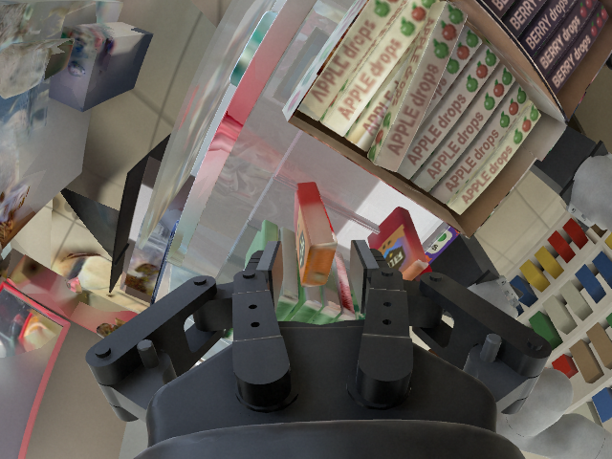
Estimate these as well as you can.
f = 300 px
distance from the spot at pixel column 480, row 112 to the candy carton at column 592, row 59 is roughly 11.3 cm
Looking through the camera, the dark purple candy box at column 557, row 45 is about 12.9 cm away.
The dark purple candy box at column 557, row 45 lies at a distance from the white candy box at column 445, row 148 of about 11.9 cm.
